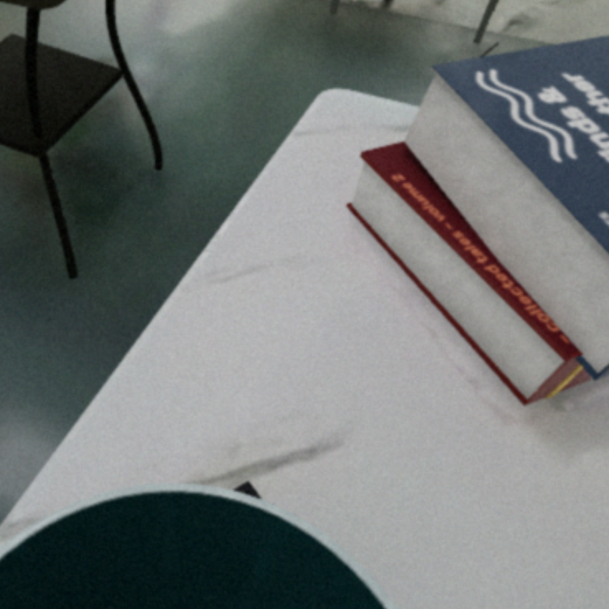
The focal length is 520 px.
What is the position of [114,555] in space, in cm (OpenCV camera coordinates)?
(-4.1, 5.4, 9.7)

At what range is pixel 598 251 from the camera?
0.27 m

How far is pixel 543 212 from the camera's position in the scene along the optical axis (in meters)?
0.29

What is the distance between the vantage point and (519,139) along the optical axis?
315 mm

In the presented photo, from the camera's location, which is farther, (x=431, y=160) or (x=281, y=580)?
(x=431, y=160)

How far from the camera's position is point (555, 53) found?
383 millimetres

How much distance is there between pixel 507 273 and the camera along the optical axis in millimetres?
308

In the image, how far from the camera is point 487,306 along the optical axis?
311 mm

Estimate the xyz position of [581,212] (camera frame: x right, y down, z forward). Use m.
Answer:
(0.120, -0.036, 0.282)

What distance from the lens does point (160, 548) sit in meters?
0.10

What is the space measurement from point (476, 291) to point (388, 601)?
25.3 centimetres

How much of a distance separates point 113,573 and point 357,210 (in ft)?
1.06

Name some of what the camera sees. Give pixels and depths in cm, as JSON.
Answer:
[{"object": "red book", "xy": [505, 330], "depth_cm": 30.4}]

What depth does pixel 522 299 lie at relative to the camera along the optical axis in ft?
0.97

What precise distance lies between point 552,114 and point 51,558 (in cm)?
33.6

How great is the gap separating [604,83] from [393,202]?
12.6 cm
